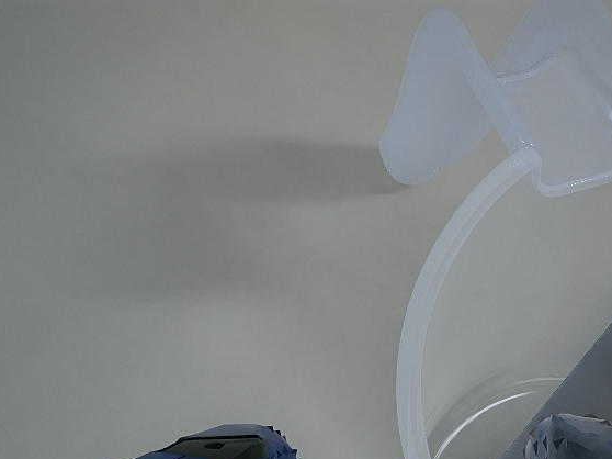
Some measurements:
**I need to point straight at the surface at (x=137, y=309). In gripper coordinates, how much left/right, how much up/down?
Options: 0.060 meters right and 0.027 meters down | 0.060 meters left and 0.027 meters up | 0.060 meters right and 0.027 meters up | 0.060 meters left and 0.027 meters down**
0.060 meters left and 0.027 meters down

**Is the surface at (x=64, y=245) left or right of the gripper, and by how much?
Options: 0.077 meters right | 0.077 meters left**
0.077 meters left

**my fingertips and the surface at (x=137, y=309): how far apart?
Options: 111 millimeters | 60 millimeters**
111 millimeters

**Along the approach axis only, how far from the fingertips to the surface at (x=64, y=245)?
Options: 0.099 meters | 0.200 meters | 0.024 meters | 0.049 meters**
0.099 meters

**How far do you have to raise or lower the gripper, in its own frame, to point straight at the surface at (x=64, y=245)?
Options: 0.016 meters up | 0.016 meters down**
0.016 meters down

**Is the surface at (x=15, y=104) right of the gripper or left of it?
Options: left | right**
left

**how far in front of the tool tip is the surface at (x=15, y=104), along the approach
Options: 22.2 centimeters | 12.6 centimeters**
12.6 centimeters

